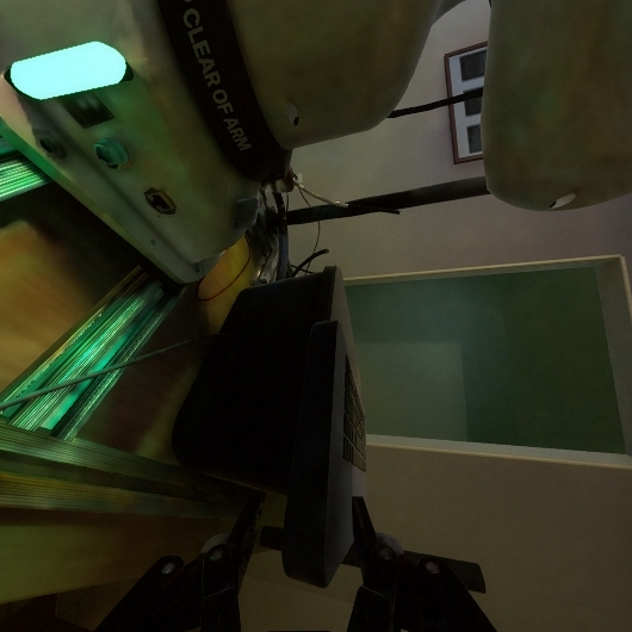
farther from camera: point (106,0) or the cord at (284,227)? the cord at (284,227)
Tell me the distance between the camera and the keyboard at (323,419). 0.146m
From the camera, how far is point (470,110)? 1.189m
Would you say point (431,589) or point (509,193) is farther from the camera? point (509,193)
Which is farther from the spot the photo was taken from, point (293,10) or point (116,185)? point (116,185)
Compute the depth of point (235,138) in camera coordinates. 0.152m
